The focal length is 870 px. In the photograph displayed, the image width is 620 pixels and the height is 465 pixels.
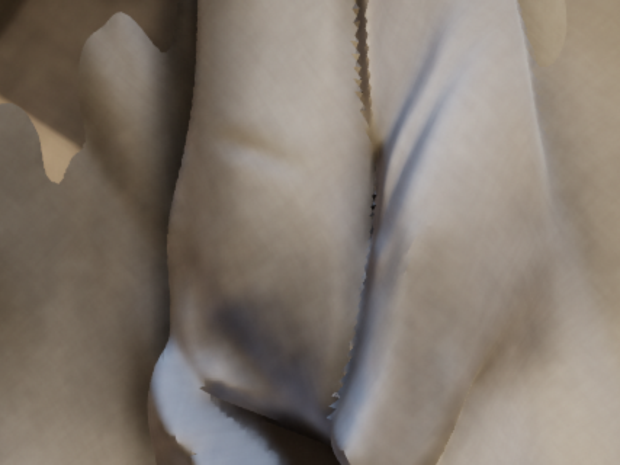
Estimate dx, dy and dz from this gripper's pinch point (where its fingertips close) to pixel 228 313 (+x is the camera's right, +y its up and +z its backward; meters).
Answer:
(-0.013, 0.012, 0.006)

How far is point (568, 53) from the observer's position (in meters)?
0.142

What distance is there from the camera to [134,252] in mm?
143

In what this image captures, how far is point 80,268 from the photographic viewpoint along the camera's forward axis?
0.146 metres

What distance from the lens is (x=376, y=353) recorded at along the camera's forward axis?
4.10 inches

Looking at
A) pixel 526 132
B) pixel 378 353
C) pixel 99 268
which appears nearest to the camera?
pixel 378 353

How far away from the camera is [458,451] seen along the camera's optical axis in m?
0.124

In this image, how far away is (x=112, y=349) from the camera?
145mm

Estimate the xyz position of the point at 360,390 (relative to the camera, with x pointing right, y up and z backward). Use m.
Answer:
(0.006, -0.019, -0.103)

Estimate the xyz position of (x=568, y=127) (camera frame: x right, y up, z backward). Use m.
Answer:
(0.043, 0.018, -0.145)

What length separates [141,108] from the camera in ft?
0.452

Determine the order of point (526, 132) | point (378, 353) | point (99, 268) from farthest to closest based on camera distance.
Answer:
1. point (99, 268)
2. point (526, 132)
3. point (378, 353)

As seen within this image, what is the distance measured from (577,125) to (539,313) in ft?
0.105

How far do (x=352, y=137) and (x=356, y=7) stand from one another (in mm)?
16

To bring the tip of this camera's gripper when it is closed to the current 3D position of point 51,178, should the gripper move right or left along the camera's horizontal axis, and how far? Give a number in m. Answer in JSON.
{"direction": "left", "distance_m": 0.045}

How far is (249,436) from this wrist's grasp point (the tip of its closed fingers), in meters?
0.012

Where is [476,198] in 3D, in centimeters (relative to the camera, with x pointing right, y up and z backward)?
(2.2, 0.4, -11.4)

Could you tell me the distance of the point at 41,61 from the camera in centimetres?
13.9

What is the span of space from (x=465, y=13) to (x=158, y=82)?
0.162 feet

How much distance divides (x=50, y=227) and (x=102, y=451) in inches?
1.53

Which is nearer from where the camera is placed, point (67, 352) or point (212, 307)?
point (212, 307)

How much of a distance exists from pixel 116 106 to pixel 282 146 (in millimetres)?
43

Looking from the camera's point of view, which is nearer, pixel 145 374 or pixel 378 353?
pixel 378 353

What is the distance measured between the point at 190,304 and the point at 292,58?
0.035 metres

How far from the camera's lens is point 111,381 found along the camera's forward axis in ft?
0.479

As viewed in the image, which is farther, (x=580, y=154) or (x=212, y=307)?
(x=580, y=154)
